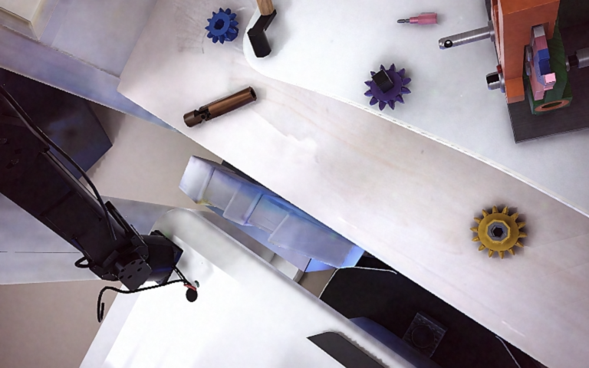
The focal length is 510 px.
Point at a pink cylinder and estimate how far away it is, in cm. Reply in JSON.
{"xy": [428, 18], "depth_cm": 54.3}
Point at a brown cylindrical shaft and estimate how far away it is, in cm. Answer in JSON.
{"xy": [229, 103], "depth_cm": 68.8}
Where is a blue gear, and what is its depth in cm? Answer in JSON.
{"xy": [219, 27], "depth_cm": 71.1}
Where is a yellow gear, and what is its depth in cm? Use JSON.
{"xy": [498, 219], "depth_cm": 54.3}
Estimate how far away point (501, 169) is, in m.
0.51
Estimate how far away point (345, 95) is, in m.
0.58
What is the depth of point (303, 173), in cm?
65.4
